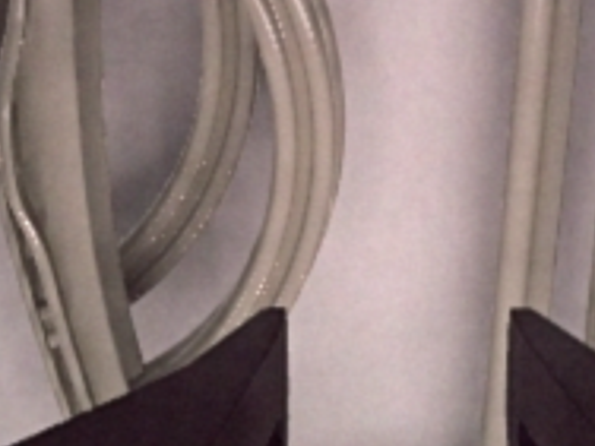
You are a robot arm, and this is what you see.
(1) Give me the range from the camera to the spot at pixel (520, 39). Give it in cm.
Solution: Its depth is about 26.4 cm.
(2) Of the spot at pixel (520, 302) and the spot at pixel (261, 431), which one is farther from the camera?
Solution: I'd go with the spot at pixel (520, 302).
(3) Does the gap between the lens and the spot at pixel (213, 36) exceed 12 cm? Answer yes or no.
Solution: Yes
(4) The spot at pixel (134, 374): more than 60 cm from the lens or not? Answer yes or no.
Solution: No
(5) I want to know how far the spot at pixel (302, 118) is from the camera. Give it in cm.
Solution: The spot at pixel (302, 118) sits about 24.6 cm away.
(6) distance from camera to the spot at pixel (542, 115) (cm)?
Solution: I'd estimate 26.9 cm.
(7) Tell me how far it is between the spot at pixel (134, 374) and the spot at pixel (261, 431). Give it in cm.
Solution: Just about 13.8 cm.
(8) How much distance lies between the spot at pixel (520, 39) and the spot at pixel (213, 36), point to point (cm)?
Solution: 5.2 cm or so.
